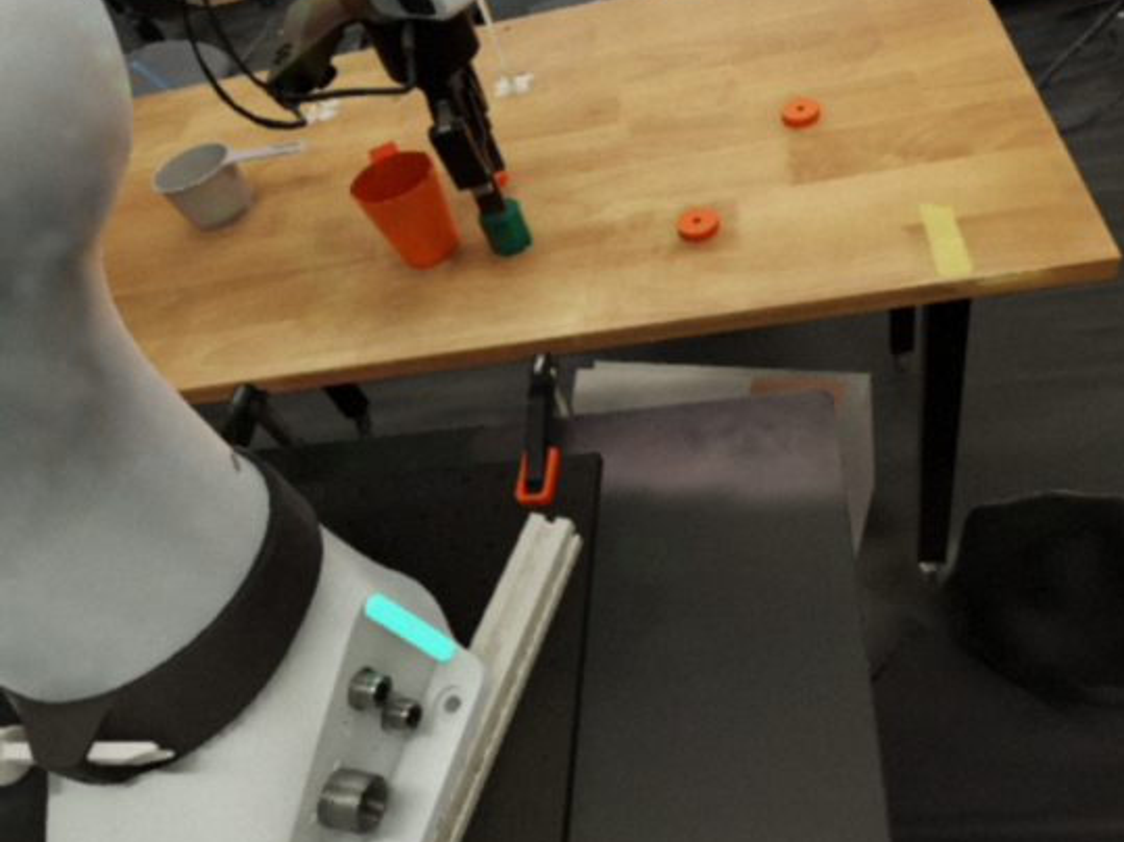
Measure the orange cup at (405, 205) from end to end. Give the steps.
True size: about 10.6 cm
Edge pixels: (382, 158), (435, 265)
Size in the image = sqrt((435 - 382)^2 + (265 - 158)^2) = 119 px
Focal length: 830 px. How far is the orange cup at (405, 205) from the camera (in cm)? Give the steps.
Distance from the camera = focal length * true size / size in the image = 830 * 10.6 / 119 = 73.9 cm
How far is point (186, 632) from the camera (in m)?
0.29
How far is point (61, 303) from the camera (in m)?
0.21
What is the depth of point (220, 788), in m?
0.31
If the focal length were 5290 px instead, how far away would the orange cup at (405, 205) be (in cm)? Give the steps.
Distance from the camera = focal length * true size / size in the image = 5290 * 10.6 / 119 = 471.2 cm
